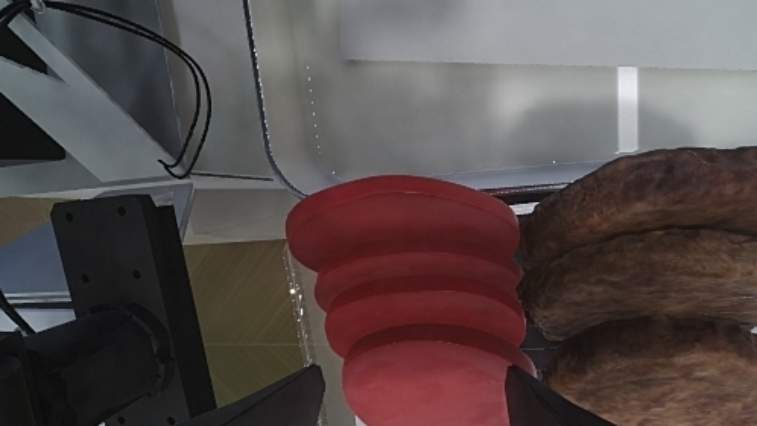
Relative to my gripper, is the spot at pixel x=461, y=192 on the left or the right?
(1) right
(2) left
(1)
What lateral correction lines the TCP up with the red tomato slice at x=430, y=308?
right: 0.5 cm
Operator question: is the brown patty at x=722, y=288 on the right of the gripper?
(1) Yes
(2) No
(1)
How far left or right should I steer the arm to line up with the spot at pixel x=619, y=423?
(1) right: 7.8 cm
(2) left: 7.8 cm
(1)
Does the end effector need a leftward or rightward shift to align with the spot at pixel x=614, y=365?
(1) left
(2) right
(2)
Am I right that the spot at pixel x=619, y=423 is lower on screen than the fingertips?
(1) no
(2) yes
(2)
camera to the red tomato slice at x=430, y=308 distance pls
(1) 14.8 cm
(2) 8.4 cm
(1)
